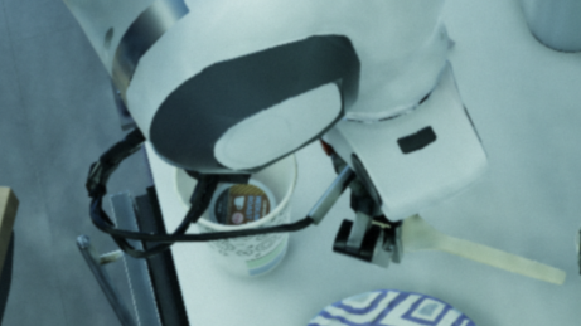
1. From this vantage point, how far off is pixel column 402, row 73 (centimeters)? Write numbers in words.
Sixty-one centimetres.
2. camera to the cream utensil at column 411, row 242 distance pls
(Unit: centimeters) Write numbers in words.
Eighty-three centimetres.
3. Tell me how far into the scene pixel column 236, row 146 sits, measured from the camera. (Unit: centimeters) Write numbers in words.
Fifty-seven centimetres.
4. Going by depth from the camera, is pixel column 269, row 324 the nearer one relative to pixel column 57, row 168?
Yep.
